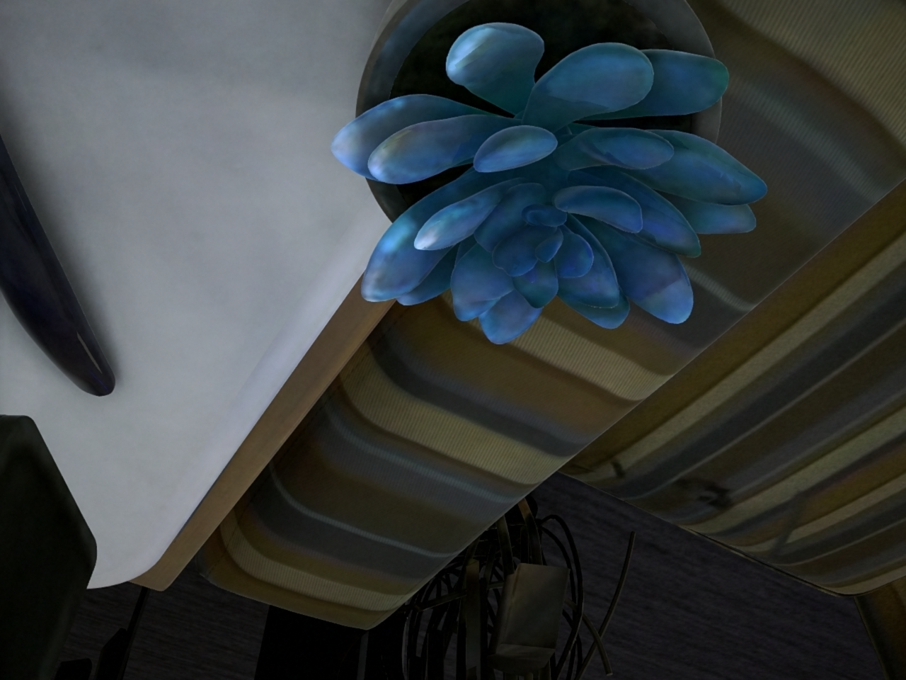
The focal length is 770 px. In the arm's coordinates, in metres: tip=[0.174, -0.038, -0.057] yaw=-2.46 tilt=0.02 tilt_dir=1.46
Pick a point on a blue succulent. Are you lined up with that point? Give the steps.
Blue succulent: at (503, 132)
Spot straight below the gripper: (495, 213)
Offset right in the image ≈ 0.000 m
Offset up in the image ≈ 0.014 m
Image right, in the arm's axes = (cos(yaw), sin(yaw)) = (cos(-2.46), sin(-2.46)) = (-0.777, -0.630)
Image up, in the arm's axes = (-sin(yaw), cos(yaw)) = (0.630, -0.777)
Move = offset right × image right + offset up × image up = 0.000 × (-0.777, -0.630) + 0.014 × (0.630, -0.777) = (0.009, -0.011) m
Goal = tip + move = (0.174, -0.038) + (0.009, -0.011) = (0.183, -0.049) m
Distance to move = √(0.009² + (-0.011)²) = 0.014 m
Lined up (within 0.02 m)? 0.014 < 0.02, so yes
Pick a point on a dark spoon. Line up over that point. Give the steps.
Dark spoon: at (47, 314)
Spot straight below the gripper: (495, 213)
Offset right in the image ≈ -0.114 m
Offset up in the image ≈ -0.068 m
Image right, in the arm's axes = (cos(yaw), sin(yaw)) = (cos(-2.46), sin(-2.46)) = (-0.777, -0.630)
Image up, in the arm's axes = (-sin(yaw), cos(yaw)) = (0.630, -0.777)
Move = offset right × image right + offset up × image up = -0.114 × (-0.777, -0.630) + (-0.068) × (0.630, -0.777) = (0.046, 0.125) m
Goal = tip + move = (0.174, -0.038) + (0.046, 0.125) = (0.220, 0.087) m
Distance to move = √(0.046² + 0.125²) = 0.133 m
Lined up before moving (within 0.02 m)? 0.133 ≥ 0.02, so no
